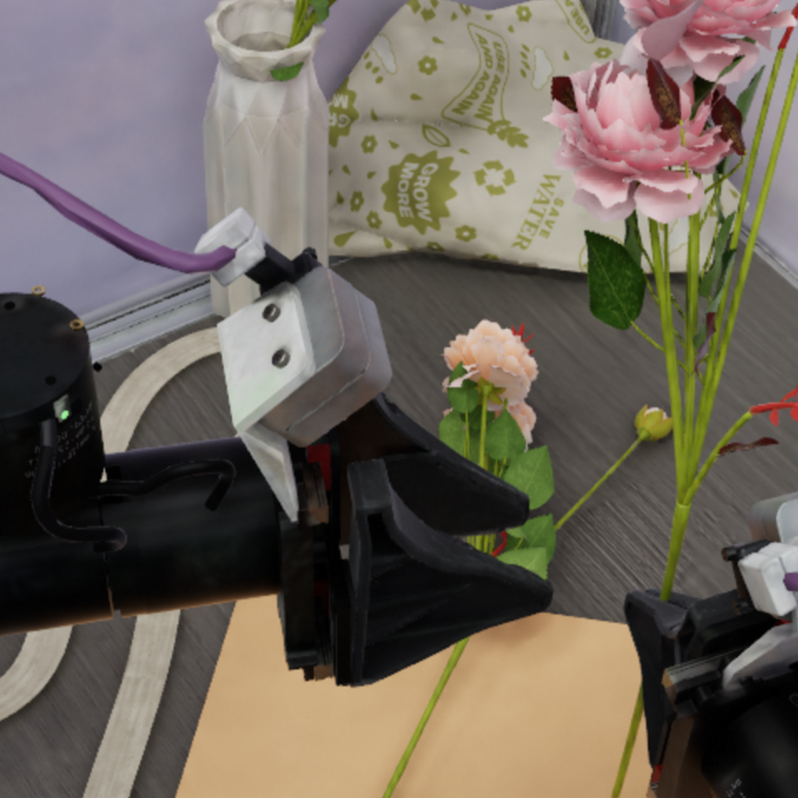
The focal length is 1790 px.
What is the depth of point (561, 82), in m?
0.60
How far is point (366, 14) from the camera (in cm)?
131.4
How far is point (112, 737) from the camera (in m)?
1.00
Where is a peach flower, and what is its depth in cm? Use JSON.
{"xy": [498, 398], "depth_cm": 113.5}
